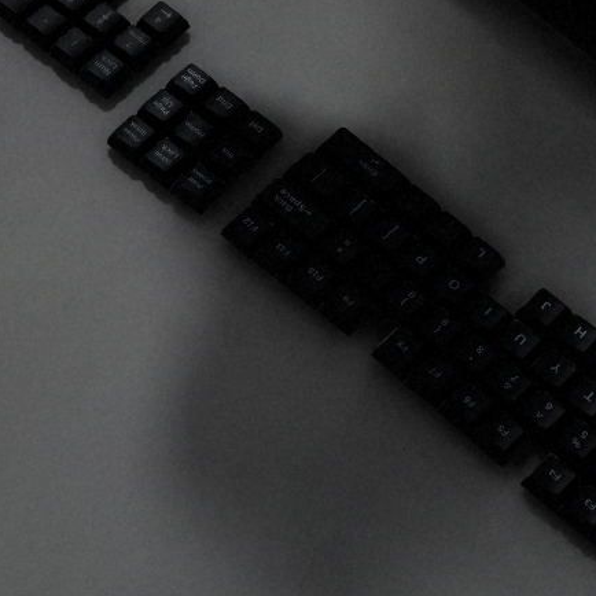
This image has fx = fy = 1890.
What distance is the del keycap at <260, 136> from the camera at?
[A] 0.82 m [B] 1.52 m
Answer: [A] 0.82 m
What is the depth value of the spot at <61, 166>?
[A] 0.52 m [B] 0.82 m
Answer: [B] 0.82 m
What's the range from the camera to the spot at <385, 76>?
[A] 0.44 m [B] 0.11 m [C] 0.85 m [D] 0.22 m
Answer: [C] 0.85 m
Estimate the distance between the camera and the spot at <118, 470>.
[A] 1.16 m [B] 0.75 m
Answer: [B] 0.75 m
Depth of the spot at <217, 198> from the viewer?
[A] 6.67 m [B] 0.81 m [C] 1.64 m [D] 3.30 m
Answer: [B] 0.81 m
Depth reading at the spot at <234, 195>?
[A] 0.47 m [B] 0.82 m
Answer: [B] 0.82 m
